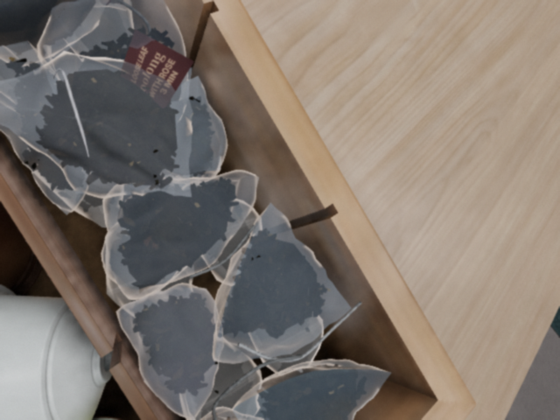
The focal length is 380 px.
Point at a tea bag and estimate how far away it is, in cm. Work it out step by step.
Position in the image: (166, 248)
Endpoints: (102, 249), (241, 225)
Apparent size = √((241 − 102)² + (249 − 225)²) = 141 px
True size ≈ 4.1 cm
Distance from the camera = focal length × true size / apparent size = 380 × 4.1 / 141 = 11.0 cm
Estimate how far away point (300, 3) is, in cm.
21.4
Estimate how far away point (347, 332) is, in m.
0.14
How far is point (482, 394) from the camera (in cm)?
21.6
